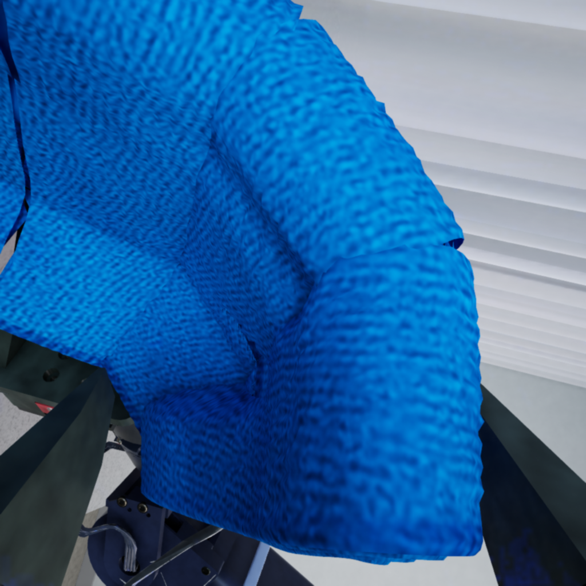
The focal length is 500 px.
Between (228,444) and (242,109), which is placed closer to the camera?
(242,109)

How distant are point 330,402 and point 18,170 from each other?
11.5 cm

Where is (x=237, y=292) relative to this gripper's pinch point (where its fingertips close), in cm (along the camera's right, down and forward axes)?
(-1.1, -2.2, 0.8)

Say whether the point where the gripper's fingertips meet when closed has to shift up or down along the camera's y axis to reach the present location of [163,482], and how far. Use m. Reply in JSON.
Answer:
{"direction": "down", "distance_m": 0.029}

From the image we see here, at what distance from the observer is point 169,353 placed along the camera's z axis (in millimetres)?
155

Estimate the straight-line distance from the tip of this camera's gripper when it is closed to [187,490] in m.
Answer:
0.039

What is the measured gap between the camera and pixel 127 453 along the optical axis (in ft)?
0.899

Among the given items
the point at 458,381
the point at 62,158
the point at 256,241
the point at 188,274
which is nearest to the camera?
the point at 458,381

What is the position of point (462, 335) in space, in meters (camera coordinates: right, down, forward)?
(0.027, 0.007, 0.079)

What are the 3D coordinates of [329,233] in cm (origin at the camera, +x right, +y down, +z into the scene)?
(0.6, -1.0, 8.4)

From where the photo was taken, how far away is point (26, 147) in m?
0.129

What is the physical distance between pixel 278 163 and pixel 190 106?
0.078 feet

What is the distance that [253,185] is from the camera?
0.310 ft

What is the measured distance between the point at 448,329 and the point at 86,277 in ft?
0.384

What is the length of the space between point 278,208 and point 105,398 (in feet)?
0.199

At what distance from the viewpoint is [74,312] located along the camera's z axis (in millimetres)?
157

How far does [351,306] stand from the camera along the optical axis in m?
0.080

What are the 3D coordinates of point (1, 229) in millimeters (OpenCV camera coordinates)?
(-87, -19, 150)

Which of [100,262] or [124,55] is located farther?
[100,262]

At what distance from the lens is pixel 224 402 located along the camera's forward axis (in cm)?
13.8

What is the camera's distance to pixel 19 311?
155mm

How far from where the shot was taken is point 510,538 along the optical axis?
93 millimetres

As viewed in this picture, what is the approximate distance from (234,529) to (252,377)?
0.039m

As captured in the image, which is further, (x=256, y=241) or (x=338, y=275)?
(x=256, y=241)

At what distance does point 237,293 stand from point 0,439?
1.933 ft

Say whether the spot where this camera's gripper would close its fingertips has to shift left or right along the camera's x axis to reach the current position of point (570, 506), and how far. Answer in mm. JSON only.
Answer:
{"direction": "right", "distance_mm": 47}

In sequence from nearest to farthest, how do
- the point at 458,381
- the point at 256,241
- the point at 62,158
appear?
1. the point at 458,381
2. the point at 256,241
3. the point at 62,158
